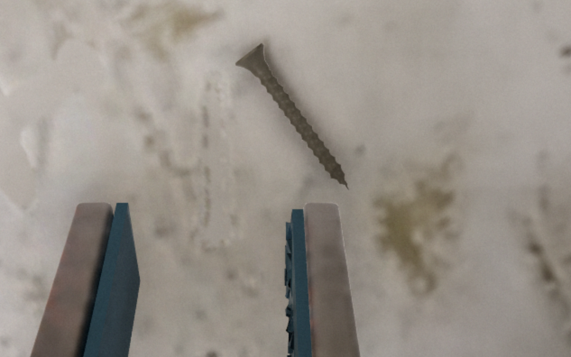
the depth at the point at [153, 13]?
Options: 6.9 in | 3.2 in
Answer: 6.9 in
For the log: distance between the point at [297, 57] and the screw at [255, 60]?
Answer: 0.4 in.
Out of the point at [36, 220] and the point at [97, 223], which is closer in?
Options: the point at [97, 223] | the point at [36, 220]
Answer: the point at [97, 223]
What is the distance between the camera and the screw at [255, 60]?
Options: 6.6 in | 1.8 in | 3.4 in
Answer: 6.6 in
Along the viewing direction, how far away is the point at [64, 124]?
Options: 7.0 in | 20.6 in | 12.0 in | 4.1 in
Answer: 7.0 in
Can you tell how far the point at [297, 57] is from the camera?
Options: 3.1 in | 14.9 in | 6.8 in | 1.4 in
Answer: 6.8 in
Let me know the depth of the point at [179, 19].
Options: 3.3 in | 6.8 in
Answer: 6.8 in
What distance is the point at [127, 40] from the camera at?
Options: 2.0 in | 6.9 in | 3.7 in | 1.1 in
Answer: 6.9 in
